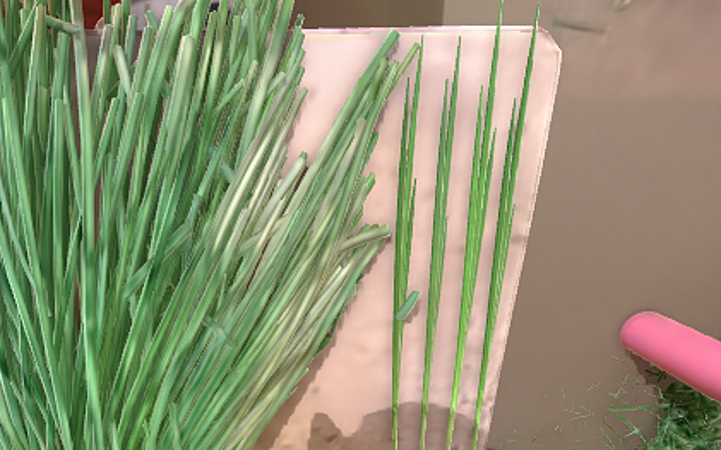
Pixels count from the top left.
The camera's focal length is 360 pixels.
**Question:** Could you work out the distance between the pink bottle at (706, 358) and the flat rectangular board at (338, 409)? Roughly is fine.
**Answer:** 0.56 m

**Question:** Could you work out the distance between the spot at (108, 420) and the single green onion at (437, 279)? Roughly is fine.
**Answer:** 0.22 m

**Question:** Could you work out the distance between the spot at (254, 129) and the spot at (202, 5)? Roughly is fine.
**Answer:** 0.06 m

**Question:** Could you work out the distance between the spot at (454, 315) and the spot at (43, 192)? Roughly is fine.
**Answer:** 0.26 m

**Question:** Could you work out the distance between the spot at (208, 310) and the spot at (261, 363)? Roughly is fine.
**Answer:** 0.05 m

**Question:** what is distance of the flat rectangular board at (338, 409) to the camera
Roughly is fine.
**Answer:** 0.27 m

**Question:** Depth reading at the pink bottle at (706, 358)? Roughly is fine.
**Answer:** 0.56 m

